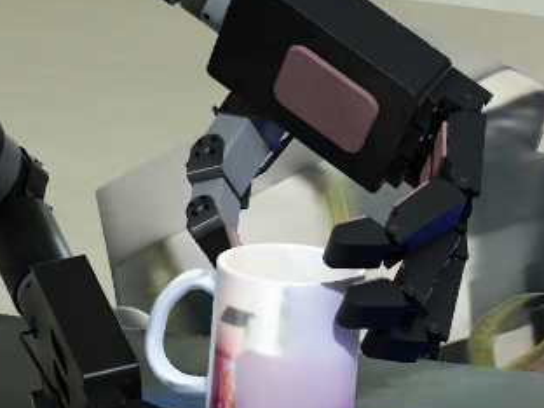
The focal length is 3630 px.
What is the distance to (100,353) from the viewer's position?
91.73 inches

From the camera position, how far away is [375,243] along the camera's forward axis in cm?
206.9

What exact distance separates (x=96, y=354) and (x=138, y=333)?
68.0cm

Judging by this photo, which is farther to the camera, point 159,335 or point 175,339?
point 175,339

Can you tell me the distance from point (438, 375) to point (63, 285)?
25.04 inches

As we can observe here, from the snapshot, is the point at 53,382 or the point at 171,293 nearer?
the point at 171,293

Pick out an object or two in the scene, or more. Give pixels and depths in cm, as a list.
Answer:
- olive-yellow looped band [532, 300]: 369.5 cm
- white coffee mug [286, 368]: 211.1 cm

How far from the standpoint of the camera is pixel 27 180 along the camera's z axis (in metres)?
2.544

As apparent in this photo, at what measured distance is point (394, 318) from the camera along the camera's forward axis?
6.895 feet

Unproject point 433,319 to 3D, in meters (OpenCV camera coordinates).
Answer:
(0.095, 0.068, 2.131)

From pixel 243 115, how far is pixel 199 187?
2.18 inches

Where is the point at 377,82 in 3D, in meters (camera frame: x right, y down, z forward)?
(0.062, -0.071, 2.137)

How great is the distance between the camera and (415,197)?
209.1 centimetres

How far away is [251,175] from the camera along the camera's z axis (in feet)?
7.344

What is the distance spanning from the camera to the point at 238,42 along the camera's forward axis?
2192 mm

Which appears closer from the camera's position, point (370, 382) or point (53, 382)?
point (53, 382)

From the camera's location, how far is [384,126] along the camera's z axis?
2160mm
